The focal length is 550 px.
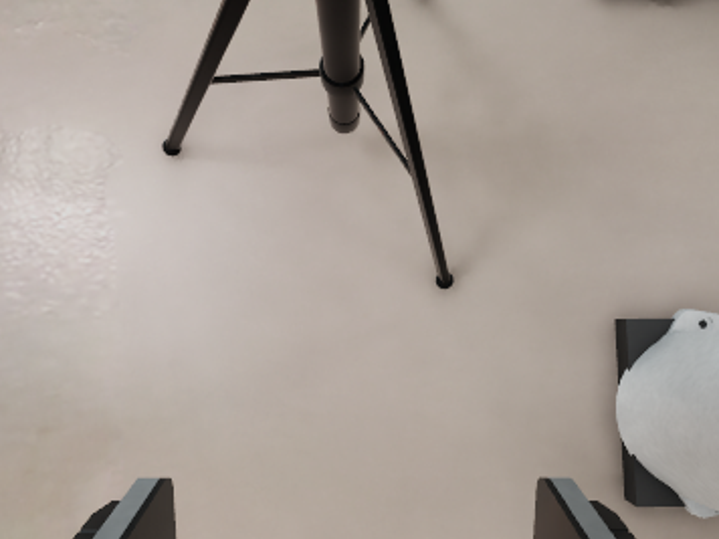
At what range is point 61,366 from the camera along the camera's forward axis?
533mm

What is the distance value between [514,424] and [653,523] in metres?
0.159

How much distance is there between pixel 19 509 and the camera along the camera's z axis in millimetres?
520

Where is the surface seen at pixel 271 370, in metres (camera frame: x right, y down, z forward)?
(-0.085, 0.098, 0.534)

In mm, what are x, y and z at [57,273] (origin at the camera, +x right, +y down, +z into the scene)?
(-297, 4, 542)

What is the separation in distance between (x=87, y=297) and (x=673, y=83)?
624 mm

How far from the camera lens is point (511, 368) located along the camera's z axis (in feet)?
1.756

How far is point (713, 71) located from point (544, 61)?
17.3 centimetres

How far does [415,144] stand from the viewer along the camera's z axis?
350 mm

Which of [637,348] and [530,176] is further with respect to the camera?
[530,176]

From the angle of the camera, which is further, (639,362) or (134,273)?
(134,273)

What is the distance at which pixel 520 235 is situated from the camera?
0.548m

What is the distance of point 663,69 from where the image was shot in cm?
56.6

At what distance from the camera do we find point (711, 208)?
1.811 feet

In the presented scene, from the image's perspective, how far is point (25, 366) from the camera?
0.533 m

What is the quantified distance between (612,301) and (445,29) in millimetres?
322

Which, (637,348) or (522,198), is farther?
(522,198)

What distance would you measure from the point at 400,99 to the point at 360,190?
0.239 metres

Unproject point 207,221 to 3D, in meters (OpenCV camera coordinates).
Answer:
(-0.151, -0.048, 0.548)

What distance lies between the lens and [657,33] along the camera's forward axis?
1.870ft

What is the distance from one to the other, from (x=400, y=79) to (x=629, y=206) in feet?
1.155
